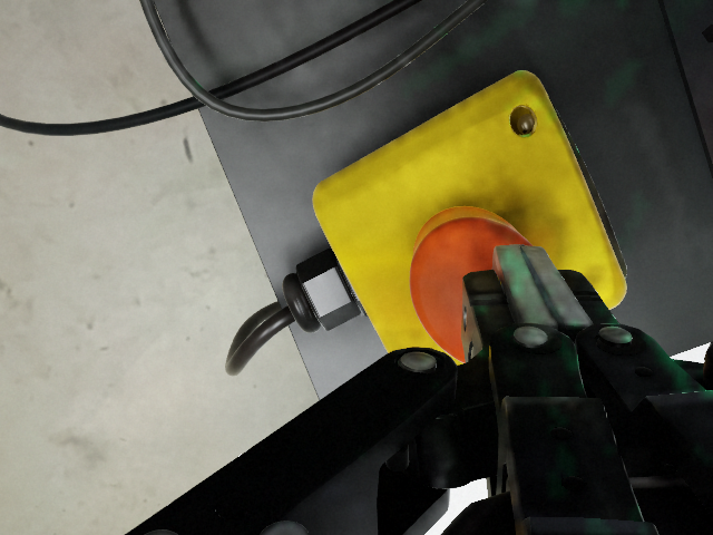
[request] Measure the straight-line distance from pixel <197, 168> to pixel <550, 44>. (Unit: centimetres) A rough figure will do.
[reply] ~91 cm.
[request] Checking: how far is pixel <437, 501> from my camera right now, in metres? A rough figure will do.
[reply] ~0.12 m.
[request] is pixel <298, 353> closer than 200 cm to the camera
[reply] Yep.
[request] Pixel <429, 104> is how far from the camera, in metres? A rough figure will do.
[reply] ~0.28 m.
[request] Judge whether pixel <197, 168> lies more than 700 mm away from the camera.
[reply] Yep.
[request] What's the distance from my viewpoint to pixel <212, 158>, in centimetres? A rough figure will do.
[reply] ~113 cm.
